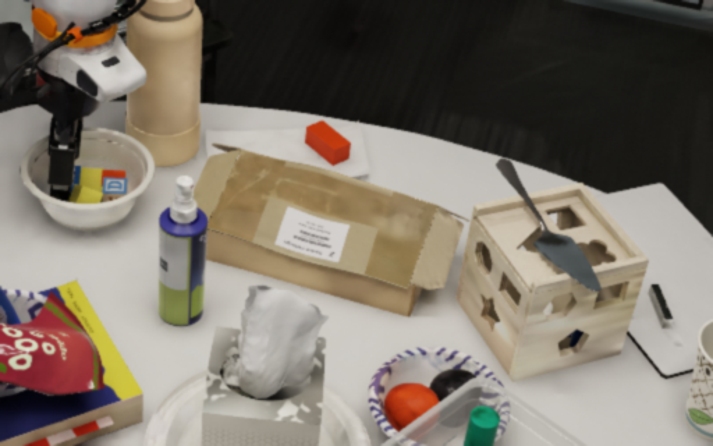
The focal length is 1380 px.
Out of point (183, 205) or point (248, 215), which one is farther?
point (248, 215)

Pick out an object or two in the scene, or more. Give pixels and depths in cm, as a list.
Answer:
- red chip bag (53,368): 130.7 cm
- brown cardboard box (332,234): 158.4 cm
- whiteboard spray bottle (174,261): 146.4 cm

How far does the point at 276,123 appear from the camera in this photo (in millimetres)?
1842

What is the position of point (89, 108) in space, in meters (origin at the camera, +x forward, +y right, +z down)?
(1.548, -0.299, -0.129)

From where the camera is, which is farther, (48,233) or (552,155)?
(552,155)

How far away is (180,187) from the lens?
1421 millimetres

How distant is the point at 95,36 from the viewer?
1.473 m

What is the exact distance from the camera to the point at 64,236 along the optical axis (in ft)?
5.332

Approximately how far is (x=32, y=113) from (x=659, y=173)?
5.784 feet

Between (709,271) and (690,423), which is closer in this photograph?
(690,423)

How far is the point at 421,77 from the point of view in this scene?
11.071 ft

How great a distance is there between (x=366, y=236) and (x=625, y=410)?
0.348m

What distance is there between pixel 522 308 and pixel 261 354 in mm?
332

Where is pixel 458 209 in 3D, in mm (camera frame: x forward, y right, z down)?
(1739, 129, -17)

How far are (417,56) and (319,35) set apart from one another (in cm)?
25.2

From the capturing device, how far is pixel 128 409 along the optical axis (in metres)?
1.391

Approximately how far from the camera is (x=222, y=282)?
1592 millimetres

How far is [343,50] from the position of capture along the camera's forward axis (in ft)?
11.255
